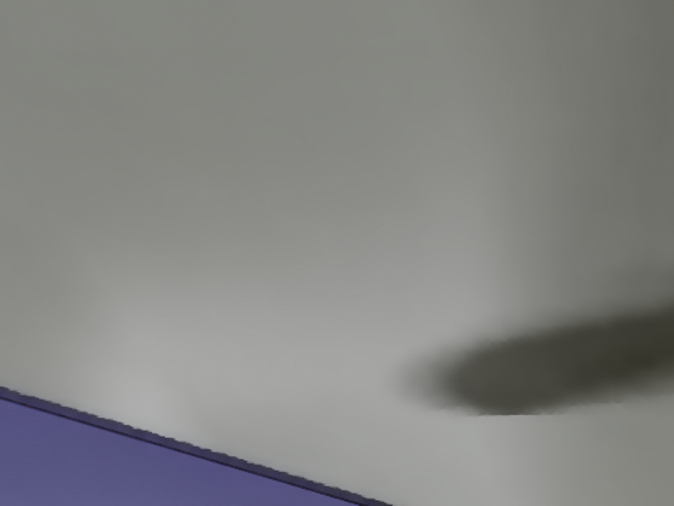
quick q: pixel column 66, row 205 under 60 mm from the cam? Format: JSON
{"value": false}
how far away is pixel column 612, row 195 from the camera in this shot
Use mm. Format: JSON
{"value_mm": 128}
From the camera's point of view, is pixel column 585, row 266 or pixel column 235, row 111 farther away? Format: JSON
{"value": "pixel column 585, row 266"}
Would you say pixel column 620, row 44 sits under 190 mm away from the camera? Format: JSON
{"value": true}
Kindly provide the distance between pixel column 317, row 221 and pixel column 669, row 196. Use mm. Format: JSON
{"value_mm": 38}
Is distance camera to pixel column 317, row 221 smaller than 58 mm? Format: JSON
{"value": false}
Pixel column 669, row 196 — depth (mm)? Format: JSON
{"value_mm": 127}
